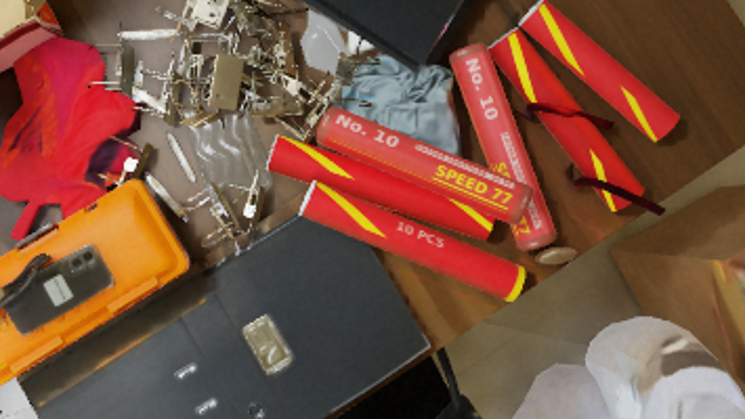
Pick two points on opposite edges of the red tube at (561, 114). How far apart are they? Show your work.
Physical span: about 38.0 cm
Edges: (503, 39), (631, 203)
Span in pixels = sqrt((631 - 503)^2 + (203 - 39)^2) = 208 px
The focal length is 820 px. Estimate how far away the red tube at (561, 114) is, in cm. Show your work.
Distance = focal length * physical span / span in pixels = 820 * 38.0 / 208 = 149.8 cm
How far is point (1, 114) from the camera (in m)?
1.524
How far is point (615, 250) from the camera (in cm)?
229.5
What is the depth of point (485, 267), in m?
1.479
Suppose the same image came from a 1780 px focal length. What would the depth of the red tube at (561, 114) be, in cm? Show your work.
Distance = focal length * physical span / span in pixels = 1780 * 38.0 / 208 = 325.2 cm
